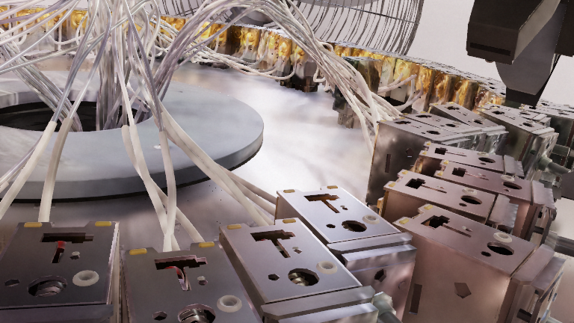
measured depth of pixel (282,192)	14.3 cm
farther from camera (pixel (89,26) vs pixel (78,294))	pixel (89,26)
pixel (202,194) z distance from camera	29.7 cm
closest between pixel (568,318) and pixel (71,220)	pixel (568,318)
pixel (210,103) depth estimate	45.7 cm
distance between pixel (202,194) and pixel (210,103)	17.8 cm
